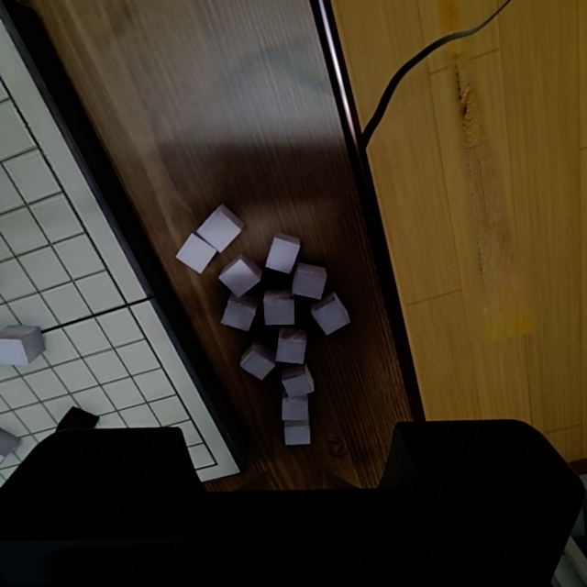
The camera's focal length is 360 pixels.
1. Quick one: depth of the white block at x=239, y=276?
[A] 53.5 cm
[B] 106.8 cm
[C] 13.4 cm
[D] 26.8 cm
C
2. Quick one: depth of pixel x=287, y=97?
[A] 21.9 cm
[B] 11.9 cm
B
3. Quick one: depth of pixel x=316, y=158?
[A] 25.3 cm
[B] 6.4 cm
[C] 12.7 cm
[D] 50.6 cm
C
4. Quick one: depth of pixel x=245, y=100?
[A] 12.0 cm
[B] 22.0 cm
A
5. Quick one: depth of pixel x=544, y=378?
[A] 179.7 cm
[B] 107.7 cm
B
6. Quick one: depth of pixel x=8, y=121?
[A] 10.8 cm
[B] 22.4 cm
A
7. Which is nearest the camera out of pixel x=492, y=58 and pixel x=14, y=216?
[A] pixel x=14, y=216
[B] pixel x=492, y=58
A
